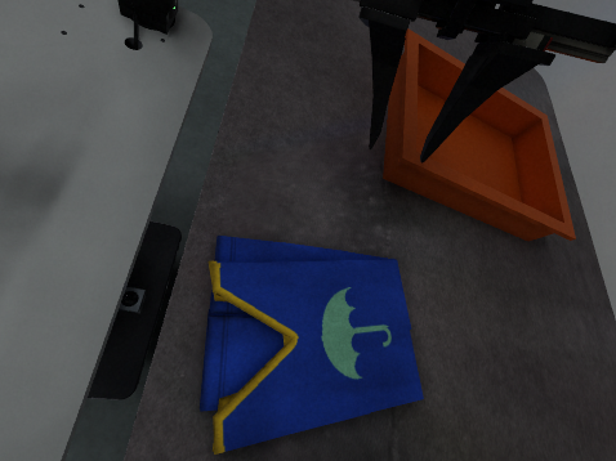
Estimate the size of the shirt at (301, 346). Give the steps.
Physical span ≈ 18.9 cm
Opposite edges: (283, 242), (315, 427)
Span in the image = √((315 − 283)² + (427 − 242)²) = 188 px
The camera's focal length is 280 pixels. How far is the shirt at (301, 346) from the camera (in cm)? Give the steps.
Distance = focal length × physical span / span in the image = 280 × 18.9 / 188 = 28.1 cm
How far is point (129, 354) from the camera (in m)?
0.74
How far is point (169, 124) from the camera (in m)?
0.33
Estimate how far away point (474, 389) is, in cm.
36.7
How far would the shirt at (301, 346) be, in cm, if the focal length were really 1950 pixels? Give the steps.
Distance = focal length × physical span / span in the image = 1950 × 18.9 / 188 = 196.0 cm
